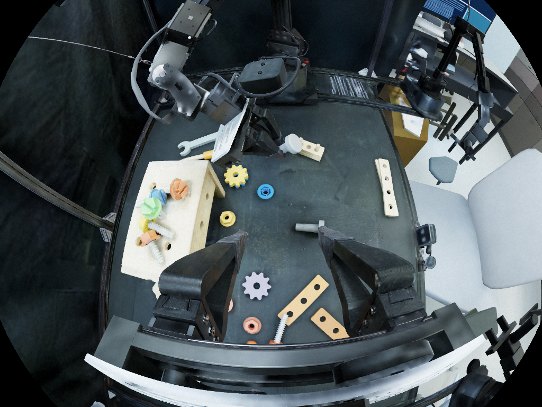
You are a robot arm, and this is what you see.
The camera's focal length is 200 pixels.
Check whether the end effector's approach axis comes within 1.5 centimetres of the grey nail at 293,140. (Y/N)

N

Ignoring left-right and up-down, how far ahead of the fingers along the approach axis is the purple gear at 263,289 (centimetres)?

The purple gear at 263,289 is 11.2 centimetres ahead.

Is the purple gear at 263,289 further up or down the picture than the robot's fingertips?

The purple gear at 263,289 is further down in the picture.

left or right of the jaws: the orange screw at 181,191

Easy: left.

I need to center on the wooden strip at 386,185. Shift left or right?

Right, as far as I can tell.

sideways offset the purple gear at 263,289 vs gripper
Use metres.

0.024 metres to the left, roughly.

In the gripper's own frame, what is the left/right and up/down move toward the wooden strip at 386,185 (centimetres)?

Go 25.6 centimetres to the right and 7.6 centimetres down.

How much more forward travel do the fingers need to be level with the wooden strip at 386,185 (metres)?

0.274 metres forward.

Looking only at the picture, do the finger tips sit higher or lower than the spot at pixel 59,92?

The finger tips are lower in the picture.

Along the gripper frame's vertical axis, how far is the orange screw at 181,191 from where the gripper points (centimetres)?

Go 2.8 centimetres down.

